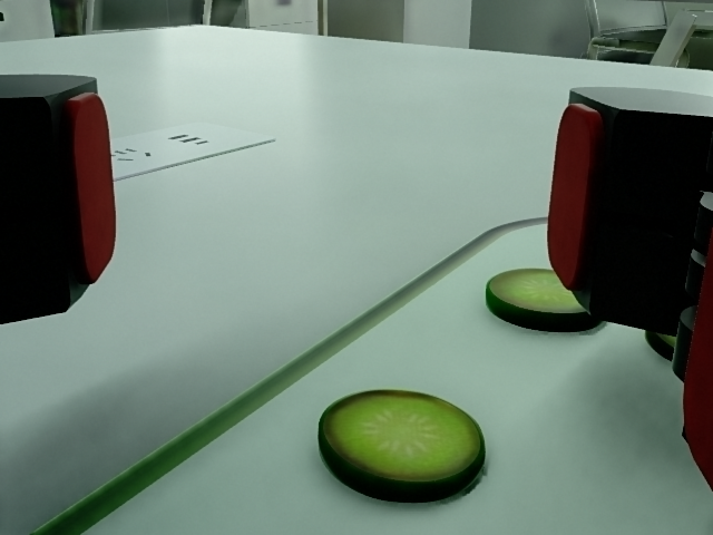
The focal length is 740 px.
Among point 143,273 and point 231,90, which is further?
point 231,90

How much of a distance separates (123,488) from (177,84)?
510 mm

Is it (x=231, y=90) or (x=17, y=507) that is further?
(x=231, y=90)

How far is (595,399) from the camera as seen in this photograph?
0.165 metres

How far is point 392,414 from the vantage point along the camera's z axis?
15.2 centimetres

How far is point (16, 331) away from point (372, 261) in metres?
0.113

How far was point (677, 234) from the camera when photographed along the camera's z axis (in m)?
0.125

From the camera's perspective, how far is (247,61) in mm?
724

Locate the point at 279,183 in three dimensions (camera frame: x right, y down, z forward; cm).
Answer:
(-3.6, -3.9, 34.2)

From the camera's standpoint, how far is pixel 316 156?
1.271 feet

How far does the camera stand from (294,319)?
215 millimetres

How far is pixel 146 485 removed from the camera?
0.138 meters

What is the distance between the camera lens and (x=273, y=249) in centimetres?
26.6

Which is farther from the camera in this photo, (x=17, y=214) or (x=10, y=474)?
(x=10, y=474)

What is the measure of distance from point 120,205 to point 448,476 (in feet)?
0.723

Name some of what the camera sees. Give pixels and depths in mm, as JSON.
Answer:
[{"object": "white power strip", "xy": [143, 147], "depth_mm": 399}, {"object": "green cucumber slice", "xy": [445, 449], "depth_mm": 142}]

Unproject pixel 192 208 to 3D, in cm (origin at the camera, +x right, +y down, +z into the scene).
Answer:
(-6.8, -2.4, 30.7)

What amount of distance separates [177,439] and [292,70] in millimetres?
562
